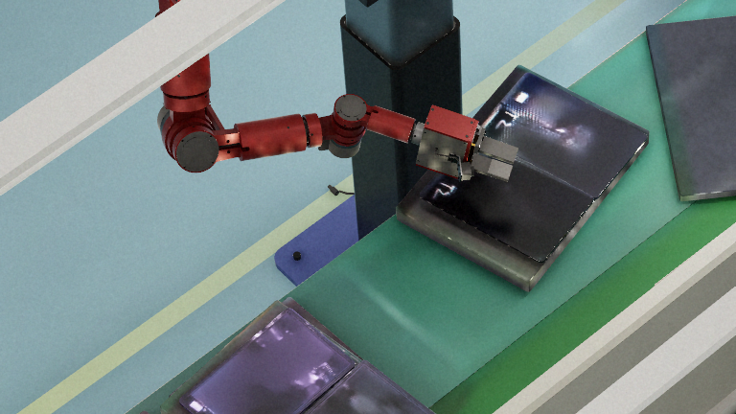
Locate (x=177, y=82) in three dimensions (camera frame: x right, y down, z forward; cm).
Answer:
(-31.5, -20.5, 444.7)

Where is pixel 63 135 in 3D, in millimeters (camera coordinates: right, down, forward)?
(-375, -88, 3314)

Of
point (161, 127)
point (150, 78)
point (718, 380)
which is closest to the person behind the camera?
point (150, 78)

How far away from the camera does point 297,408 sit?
4320 millimetres

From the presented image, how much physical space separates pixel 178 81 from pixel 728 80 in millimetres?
1000

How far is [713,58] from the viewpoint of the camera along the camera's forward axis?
15.689 ft

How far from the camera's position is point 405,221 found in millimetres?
4612

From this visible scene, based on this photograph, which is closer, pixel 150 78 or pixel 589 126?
pixel 150 78

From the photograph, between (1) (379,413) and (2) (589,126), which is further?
(2) (589,126)

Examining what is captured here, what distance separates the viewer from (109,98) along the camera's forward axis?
3344 millimetres

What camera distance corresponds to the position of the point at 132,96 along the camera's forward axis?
336.3cm

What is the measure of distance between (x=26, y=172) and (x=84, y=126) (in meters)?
0.092

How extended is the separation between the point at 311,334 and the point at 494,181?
1.492 ft

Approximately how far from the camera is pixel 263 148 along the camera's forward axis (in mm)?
4485

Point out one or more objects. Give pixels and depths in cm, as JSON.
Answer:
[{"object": "tablet", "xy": [546, 116], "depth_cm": 469.3}, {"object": "purple rectangular panel", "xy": [299, 373], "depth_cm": 435.8}]

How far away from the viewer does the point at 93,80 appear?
3.362 meters

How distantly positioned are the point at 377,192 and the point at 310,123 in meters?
0.689

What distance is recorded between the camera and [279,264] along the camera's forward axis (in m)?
5.476
